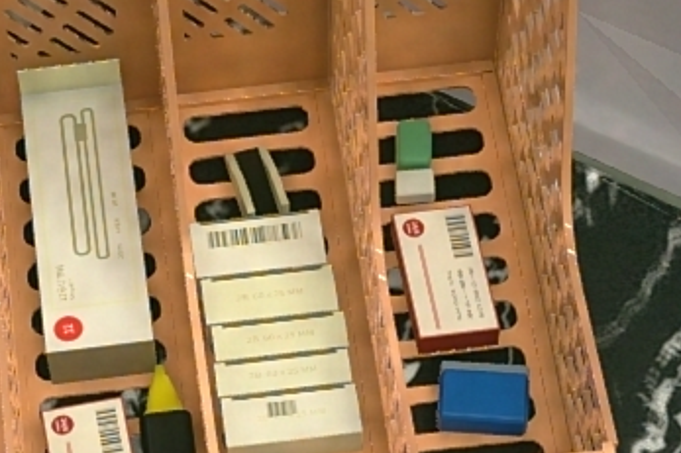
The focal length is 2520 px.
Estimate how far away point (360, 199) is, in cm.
110.7
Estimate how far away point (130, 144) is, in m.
1.202
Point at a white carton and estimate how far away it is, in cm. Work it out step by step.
Position in the image: (67, 238)
Edge pixels: (66, 64), (103, 378)
Apparent size = √((103 − 66)² + (378 − 64)²) = 316 px
Physical size ≈ 15.1 cm
Depth = focal length × physical size ÷ apparent size = 2520 × 15.1 ÷ 316 = 120.4 cm
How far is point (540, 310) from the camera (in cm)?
114.4
